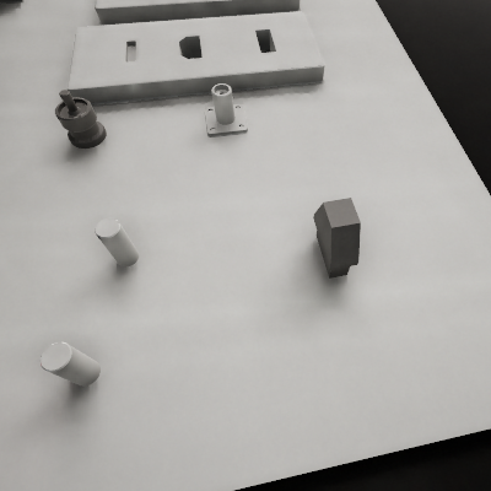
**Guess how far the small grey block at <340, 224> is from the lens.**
roughly 11.2 centimetres

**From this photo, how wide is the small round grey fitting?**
roughly 1.4 centimetres

